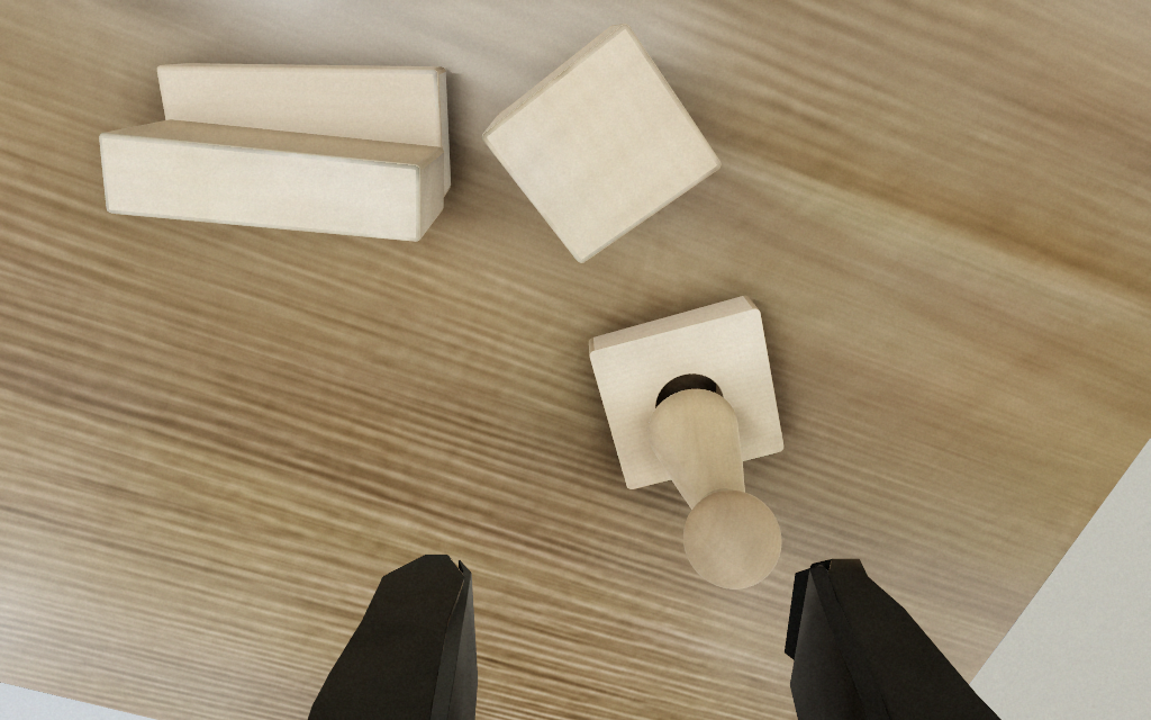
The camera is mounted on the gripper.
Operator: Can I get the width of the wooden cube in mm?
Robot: 31 millimetres
